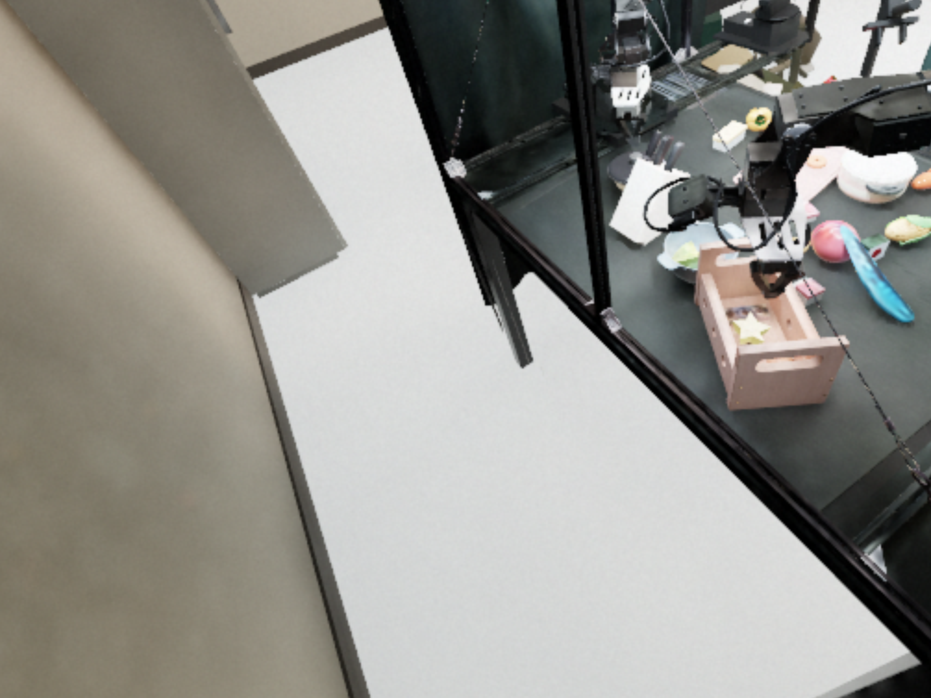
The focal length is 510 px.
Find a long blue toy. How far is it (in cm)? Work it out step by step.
Position in the image: (881, 289)
Edge pixels: (842, 238), (906, 323)
Size in the image = sqrt((906 - 842)^2 + (323 - 238)^2) = 106 px
Actual size ≈ 15.3 cm
Distance from the camera = focal length * actual size / size in the image = 510 * 15.3 / 106 = 73.6 cm
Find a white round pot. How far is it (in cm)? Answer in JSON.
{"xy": [854, 184], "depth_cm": 92.1}
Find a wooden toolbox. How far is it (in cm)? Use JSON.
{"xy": [820, 358], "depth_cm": 62.1}
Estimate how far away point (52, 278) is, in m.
0.914
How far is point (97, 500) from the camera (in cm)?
72.0
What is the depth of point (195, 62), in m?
1.649
